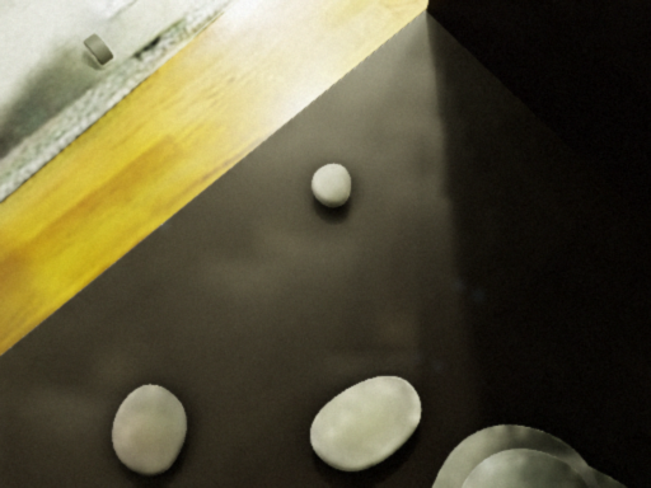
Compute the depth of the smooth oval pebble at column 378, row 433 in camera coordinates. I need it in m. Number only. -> 0.291
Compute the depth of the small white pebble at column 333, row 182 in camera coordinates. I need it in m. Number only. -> 0.321
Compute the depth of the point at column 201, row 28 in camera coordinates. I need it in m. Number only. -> 1.171
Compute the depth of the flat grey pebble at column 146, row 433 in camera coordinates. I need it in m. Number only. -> 0.293
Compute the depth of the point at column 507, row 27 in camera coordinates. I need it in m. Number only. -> 0.308
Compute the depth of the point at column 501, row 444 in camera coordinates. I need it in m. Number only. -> 0.281
